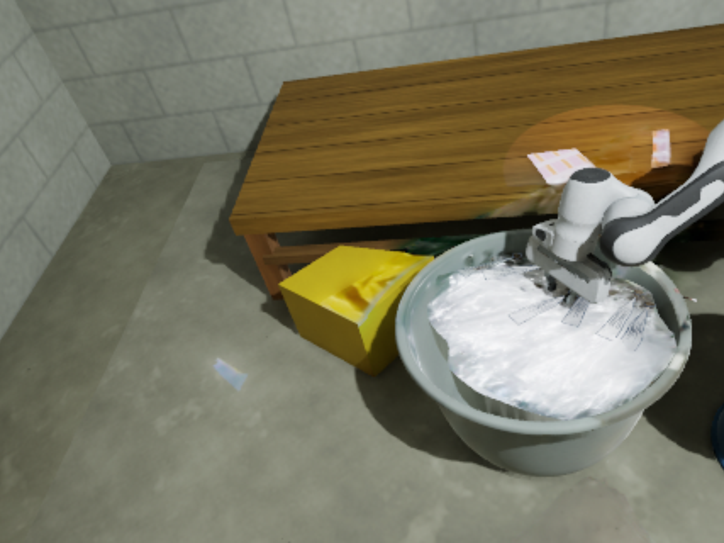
From the camera's viewpoint, the farther of the spot at 24,355 and the spot at 594,297 is the spot at 24,355.
From where the picture was taken, the spot at 329,60 is about 7ft away.
The range from the camera to the whitish striped strip at pixel 634,336 is 4ft.
The spot at 626,323 appears at a camera distance of 4ft.
The distance from the camera to the spot at 512,26 is 7ft.
